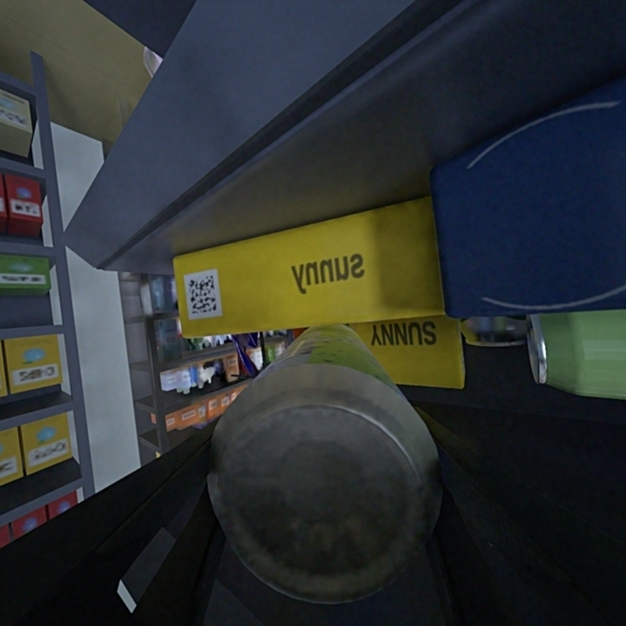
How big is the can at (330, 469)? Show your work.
Real span ≈ 5.9 cm
Opposite edges: (230, 545), (413, 408)
Apparent span = sqrt((413 - 230)^2 + (545 - 408)^2) = 229 px
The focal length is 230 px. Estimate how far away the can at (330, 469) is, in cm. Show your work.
Distance from the camera = focal length * real span / apparent span = 230 * 5.9 / 229 = 5.9 cm
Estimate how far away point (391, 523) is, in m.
0.060
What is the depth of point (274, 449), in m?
0.064
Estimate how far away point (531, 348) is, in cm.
17.1
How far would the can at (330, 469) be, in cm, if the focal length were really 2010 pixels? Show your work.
Distance from the camera = focal length * real span / apparent span = 2010 * 5.9 / 229 = 51.8 cm
